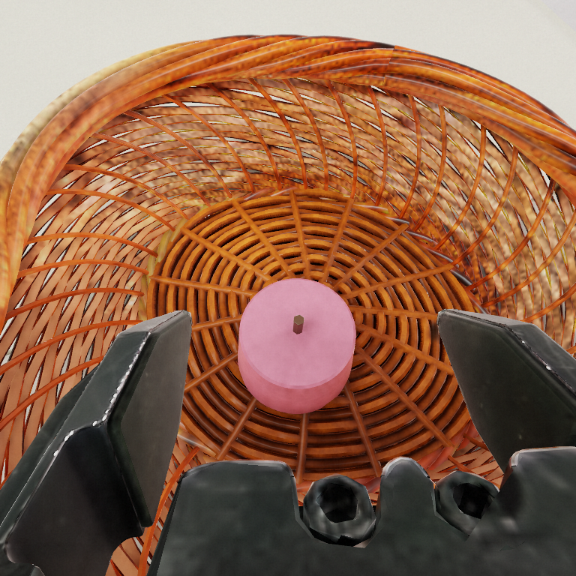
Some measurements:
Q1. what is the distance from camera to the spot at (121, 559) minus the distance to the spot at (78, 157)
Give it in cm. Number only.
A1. -6.2

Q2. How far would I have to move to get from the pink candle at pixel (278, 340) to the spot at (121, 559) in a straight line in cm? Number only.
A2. 8.8

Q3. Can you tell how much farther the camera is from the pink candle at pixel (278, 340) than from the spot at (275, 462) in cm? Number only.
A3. 12.6

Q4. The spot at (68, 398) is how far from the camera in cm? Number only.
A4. 7.2

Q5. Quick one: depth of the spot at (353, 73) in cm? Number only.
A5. 18.8

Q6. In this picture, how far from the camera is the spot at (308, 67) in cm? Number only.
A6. 18.8

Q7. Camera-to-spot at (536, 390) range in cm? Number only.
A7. 6.8

